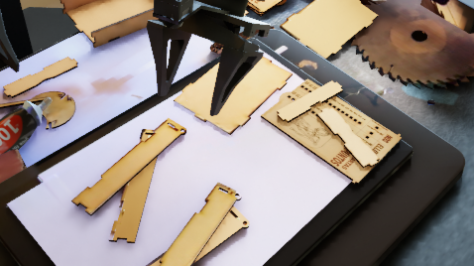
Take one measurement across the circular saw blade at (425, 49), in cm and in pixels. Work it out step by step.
True span: about 15.5 cm
Opposite edges: (375, 17), (468, 76)
Apparent span = sqrt((468 - 375)^2 + (76 - 17)^2) = 110 px
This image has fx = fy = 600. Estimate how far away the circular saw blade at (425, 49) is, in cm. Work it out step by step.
Depth = focal length * true span / apparent span = 600 * 15.5 / 110 = 84.5 cm
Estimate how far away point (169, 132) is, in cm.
62.4
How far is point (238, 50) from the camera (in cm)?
54.7
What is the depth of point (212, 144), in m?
0.625
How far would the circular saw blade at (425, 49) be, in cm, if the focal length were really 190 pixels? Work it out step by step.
Depth = focal length * true span / apparent span = 190 * 15.5 / 110 = 26.8 cm
